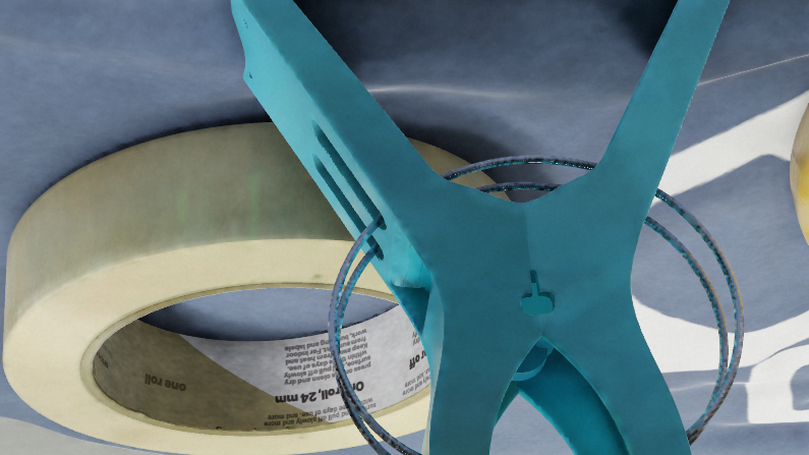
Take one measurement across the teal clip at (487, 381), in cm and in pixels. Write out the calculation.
Physical size ~ 5.8 cm
Edges: (339, 389), (737, 370)
Apparent size = sqrt((737 - 339)**2 + (389 - 370)**2) = 398 px
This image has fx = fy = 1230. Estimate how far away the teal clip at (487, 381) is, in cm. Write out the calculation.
Depth = focal length * physical size / apparent size = 1230 * 5.8 / 398 = 17.9 cm
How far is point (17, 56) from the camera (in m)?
0.203
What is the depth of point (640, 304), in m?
0.301
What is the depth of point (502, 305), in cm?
16.7
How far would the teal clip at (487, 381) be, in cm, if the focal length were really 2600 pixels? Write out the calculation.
Depth = focal length * physical size / apparent size = 2600 * 5.8 / 398 = 37.9 cm
